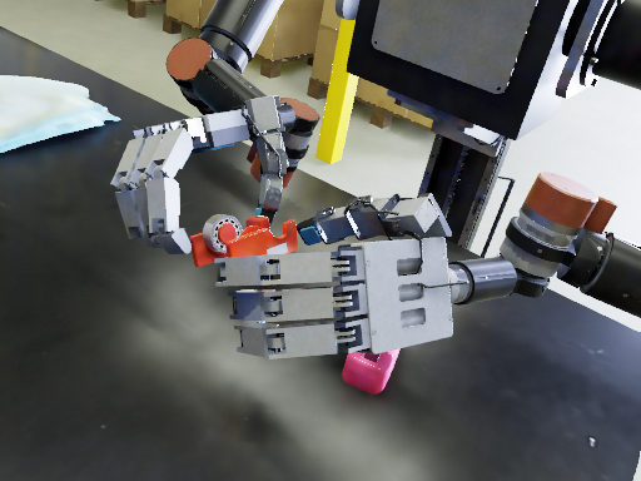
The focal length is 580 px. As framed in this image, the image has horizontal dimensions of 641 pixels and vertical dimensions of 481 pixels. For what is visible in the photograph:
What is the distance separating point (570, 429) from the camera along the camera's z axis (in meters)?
0.718

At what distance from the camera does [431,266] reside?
574 mm

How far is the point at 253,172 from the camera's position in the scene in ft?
3.079

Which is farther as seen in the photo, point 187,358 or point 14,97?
point 14,97

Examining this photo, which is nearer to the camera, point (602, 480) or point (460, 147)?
point (602, 480)

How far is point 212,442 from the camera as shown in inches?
24.12

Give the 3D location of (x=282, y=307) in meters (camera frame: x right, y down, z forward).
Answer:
(-0.034, 0.060, 0.521)

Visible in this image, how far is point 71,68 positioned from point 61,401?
1.031 metres

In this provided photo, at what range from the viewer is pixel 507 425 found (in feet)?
2.313

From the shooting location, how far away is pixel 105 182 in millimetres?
1004

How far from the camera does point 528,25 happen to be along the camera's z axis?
2.511ft

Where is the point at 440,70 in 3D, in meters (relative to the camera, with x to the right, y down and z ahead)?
(0.176, -0.250, 0.859)

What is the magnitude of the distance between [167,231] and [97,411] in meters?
0.207

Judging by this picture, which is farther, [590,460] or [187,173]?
[187,173]

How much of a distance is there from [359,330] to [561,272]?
29.0 cm

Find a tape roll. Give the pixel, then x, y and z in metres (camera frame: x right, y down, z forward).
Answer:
(212,238), at (-0.117, -0.002, 0.632)

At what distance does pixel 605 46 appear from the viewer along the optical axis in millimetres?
744

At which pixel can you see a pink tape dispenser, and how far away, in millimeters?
(374,375), 690 millimeters

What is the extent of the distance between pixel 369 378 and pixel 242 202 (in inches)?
17.76
